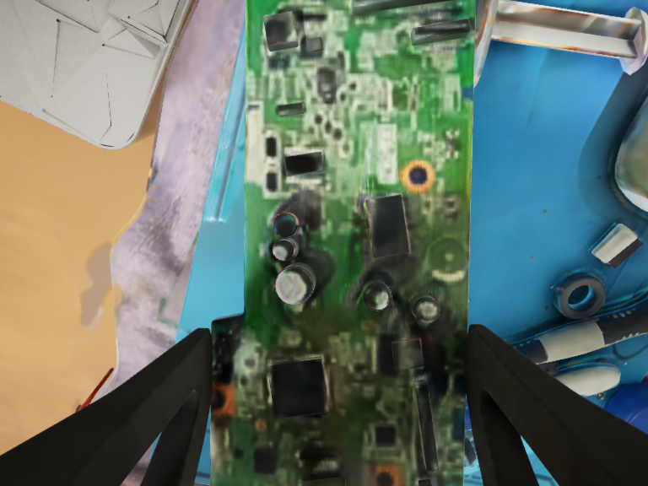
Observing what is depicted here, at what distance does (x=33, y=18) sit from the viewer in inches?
25.47

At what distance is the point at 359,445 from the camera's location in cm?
11.3

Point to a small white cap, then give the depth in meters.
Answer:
(603, 254), 0.199 meters

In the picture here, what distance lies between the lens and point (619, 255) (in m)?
0.203

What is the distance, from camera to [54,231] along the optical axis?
101.3 cm

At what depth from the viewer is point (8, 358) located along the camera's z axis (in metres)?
1.124

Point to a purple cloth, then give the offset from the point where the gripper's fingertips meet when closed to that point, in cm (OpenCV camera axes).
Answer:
(151, 285), offset (-8.0, -0.6, 9.3)

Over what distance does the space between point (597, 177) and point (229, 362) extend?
0.562 feet

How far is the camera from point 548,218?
20.1 centimetres

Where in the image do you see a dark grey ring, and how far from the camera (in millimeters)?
(580, 312), 211 millimeters

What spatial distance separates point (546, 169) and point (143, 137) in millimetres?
701

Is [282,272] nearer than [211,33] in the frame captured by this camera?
Yes

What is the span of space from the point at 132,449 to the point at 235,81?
0.139 m

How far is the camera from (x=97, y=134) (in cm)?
70.7

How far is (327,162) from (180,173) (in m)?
0.099

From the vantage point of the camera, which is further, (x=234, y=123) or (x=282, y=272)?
(x=234, y=123)

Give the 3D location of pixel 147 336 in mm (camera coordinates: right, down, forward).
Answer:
(-83, 44, 215)

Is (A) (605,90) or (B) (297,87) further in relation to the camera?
(A) (605,90)

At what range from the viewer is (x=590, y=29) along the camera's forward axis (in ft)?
0.525

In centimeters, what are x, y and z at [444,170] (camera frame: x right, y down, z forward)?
(2.9, -1.7, 11.0)
